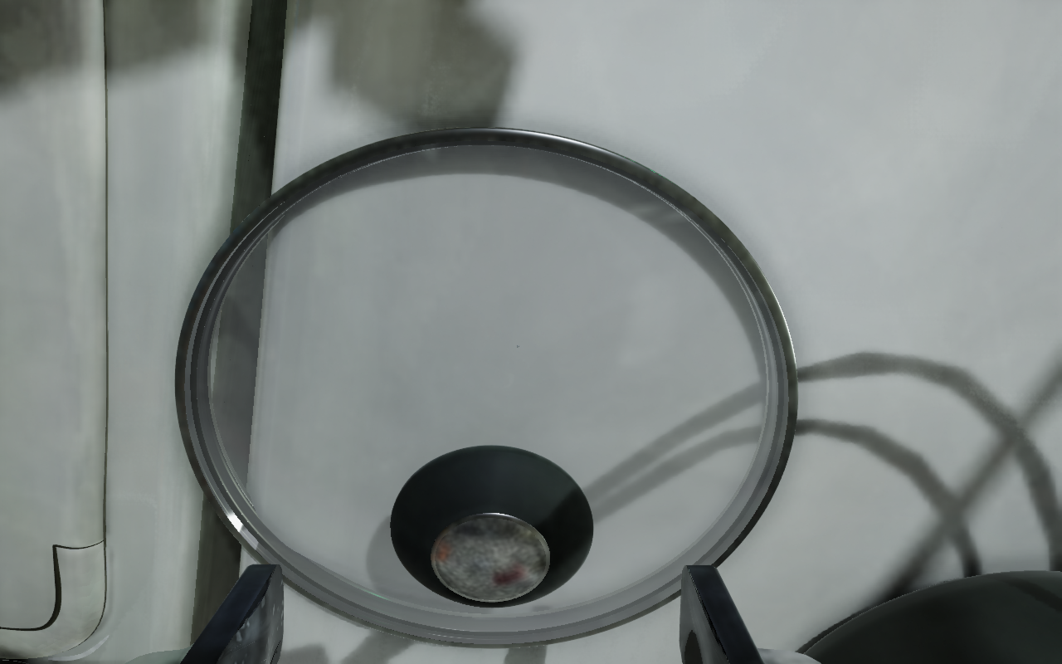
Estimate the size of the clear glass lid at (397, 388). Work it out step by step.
True size ~ 18.5 cm
Endpoints: (175, 388), (797, 388)
Apparent size = 797 - 175 = 622 px
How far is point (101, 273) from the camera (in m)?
0.208
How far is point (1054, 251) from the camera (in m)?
0.213
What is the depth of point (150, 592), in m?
0.266
